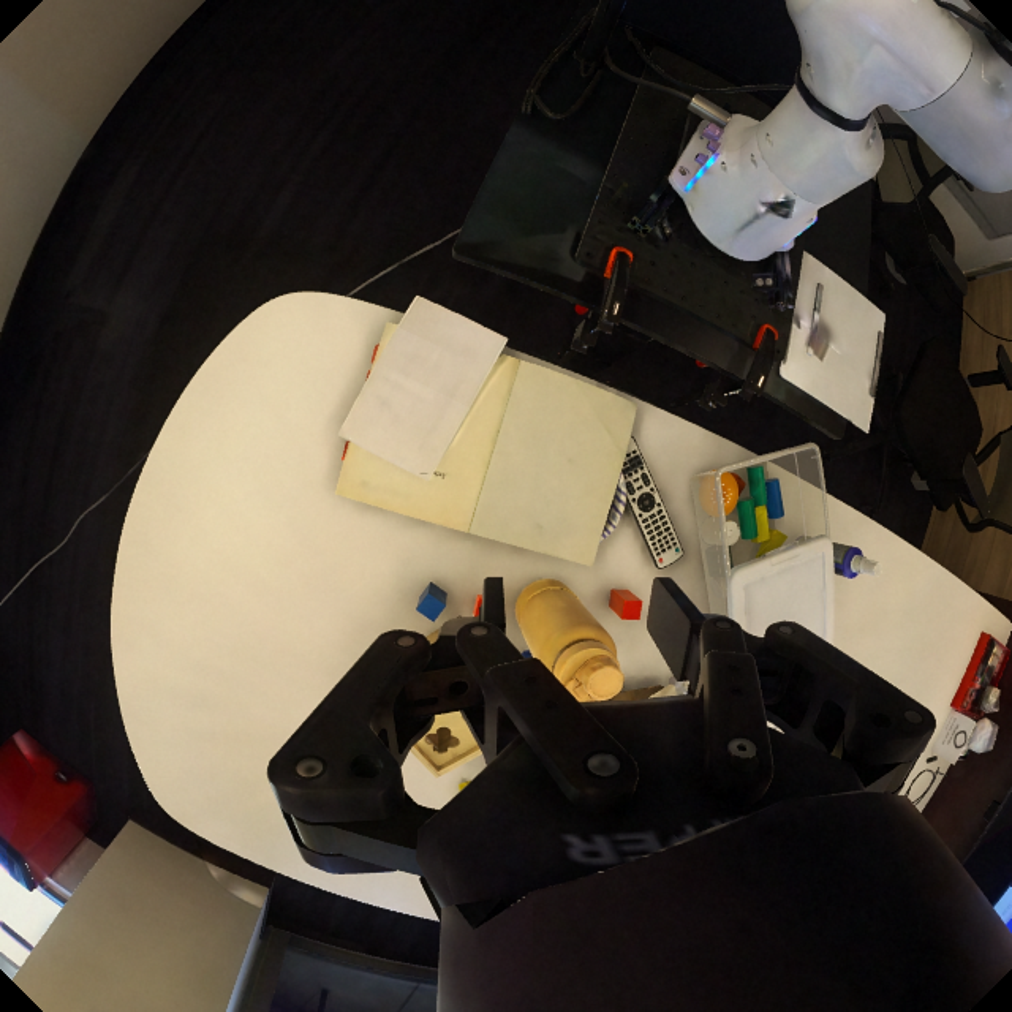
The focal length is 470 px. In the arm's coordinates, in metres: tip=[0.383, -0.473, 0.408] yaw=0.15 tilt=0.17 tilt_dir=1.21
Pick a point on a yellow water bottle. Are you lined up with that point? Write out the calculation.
Yellow water bottle: pixel (544, 601)
Where the gripper would land: (487, 493)
Error right in the image ≈ 0.073 m
Error up in the image ≈ -0.132 m
Image right, in the arm's axes = (cos(yaw), sin(yaw)) = (cos(0.15), sin(0.15)) = (0.989, 0.149)
Image up, in the arm's axes = (-sin(yaw), cos(yaw)) = (-0.149, 0.989)
Move = error right · image right + error up · image up = 0.073 · (0.989, 0.149) + (-0.132) · (-0.149, 0.989) = (0.092, -0.120) m
Goal = tip + move = (0.383, -0.473) + (0.092, -0.120) = (0.475, -0.593) m
Length of the move = √(0.092² + (-0.120)²) = 0.151 m
Lined up (within 0.02 m)? 0.151 ≥ 0.02, so no
